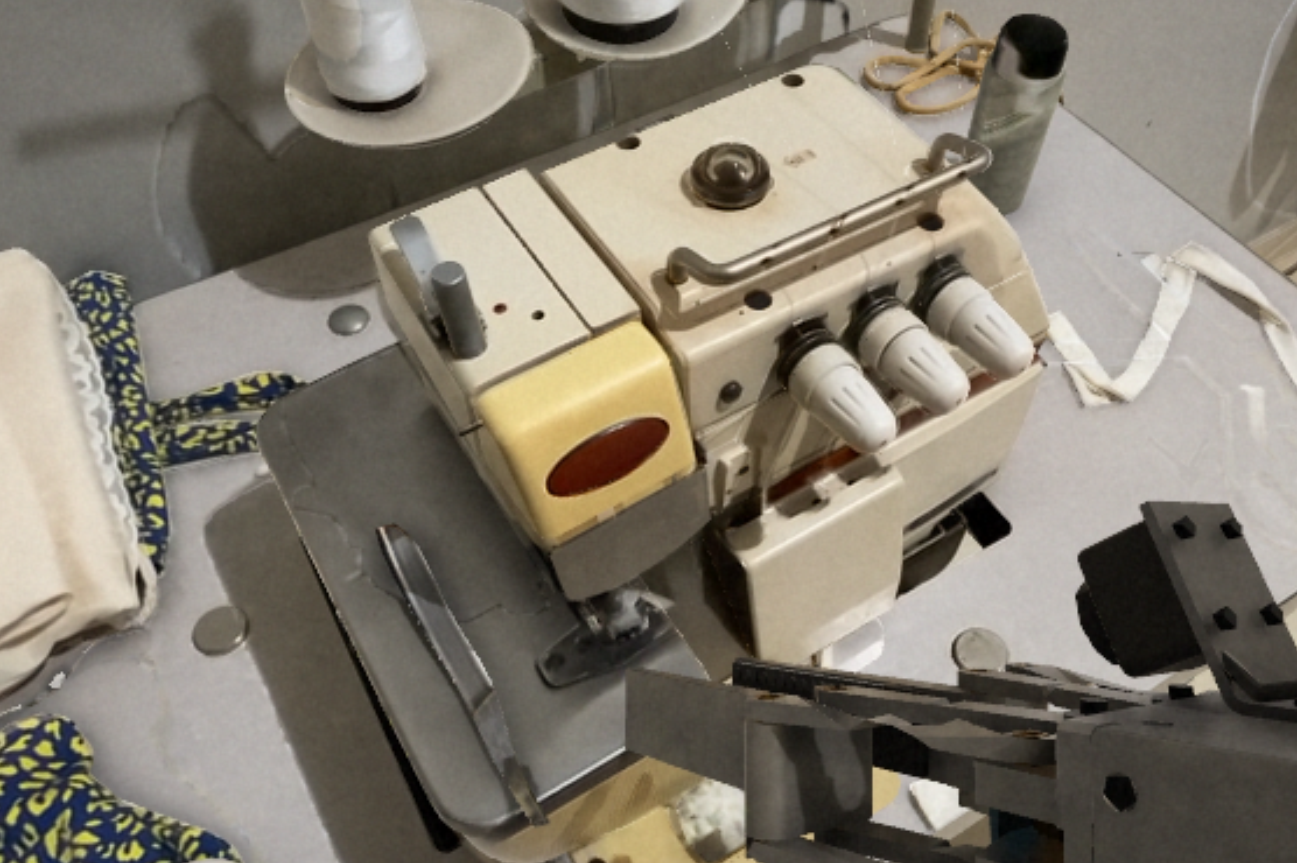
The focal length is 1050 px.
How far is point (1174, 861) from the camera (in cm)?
14.1
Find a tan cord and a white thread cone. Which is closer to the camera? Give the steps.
Tan cord: at (978, 40), depth: about 74.1 cm
White thread cone: at (355, 64), depth: about 49.4 cm
Comparison: 49.4 < 74.1
Closer to the camera: white thread cone
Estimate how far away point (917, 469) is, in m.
0.448
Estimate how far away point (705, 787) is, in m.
0.458
